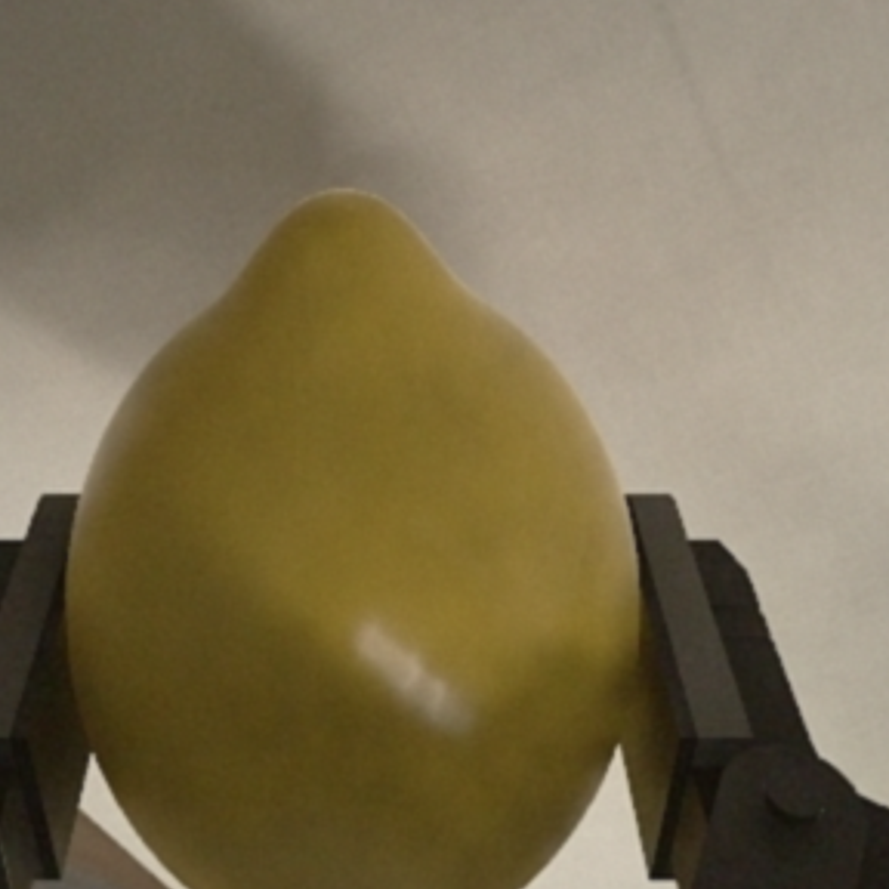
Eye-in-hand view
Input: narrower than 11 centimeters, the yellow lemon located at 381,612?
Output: Yes.
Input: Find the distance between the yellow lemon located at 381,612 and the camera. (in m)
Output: 0.101
